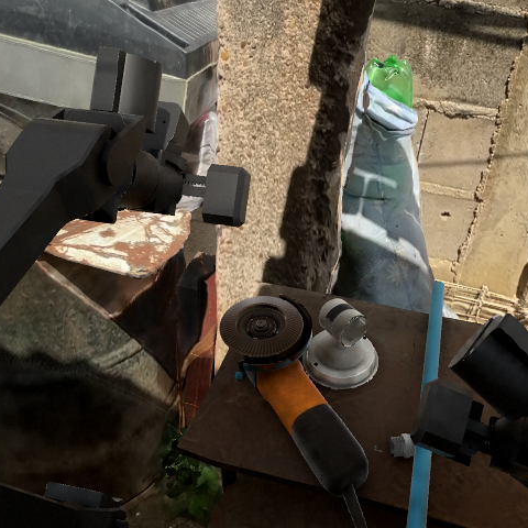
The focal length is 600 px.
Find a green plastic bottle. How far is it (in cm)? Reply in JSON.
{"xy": [395, 81], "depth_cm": 109.7}
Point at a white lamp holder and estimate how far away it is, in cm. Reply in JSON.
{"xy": [353, 355], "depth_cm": 85.8}
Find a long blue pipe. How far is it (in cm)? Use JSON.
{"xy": [424, 473], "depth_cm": 69.2}
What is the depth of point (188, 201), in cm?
104.5
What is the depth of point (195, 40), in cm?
89.1
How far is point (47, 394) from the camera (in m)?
1.158
